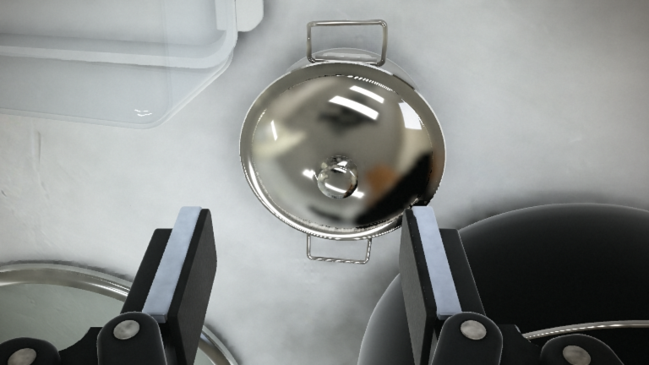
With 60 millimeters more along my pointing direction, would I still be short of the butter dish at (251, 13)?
Yes.
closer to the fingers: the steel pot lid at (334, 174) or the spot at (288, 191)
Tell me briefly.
The steel pot lid at (334, 174) — that one's closer.
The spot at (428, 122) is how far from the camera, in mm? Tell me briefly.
The depth is 245 millimeters.
